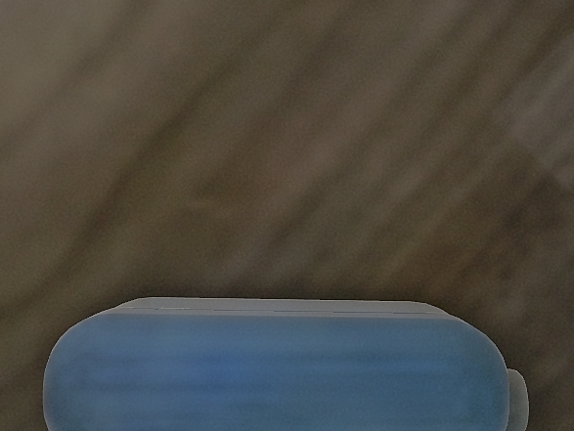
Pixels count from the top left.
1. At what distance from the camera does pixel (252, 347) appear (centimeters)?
Roughly 7.5 cm.
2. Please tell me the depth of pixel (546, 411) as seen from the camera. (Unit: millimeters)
Roughly 103 mm.
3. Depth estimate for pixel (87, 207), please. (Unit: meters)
Roughly 0.105 m.
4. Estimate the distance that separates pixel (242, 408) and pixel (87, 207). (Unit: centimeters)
Roughly 4.4 cm.
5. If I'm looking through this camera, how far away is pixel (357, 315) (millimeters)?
Roughly 83 mm.
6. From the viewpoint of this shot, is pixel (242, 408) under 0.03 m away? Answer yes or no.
No.
